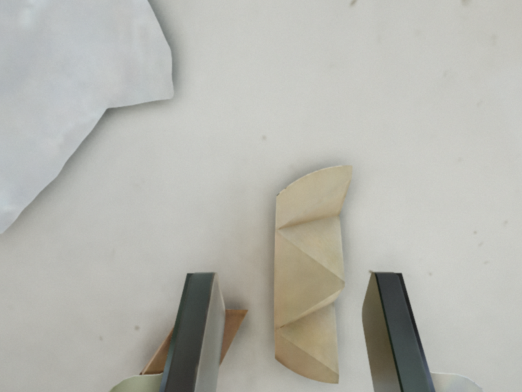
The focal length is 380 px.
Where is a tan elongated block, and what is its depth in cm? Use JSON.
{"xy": [302, 240], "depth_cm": 12.0}
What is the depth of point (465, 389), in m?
0.079
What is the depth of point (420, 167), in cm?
13.3
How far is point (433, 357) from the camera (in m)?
0.154
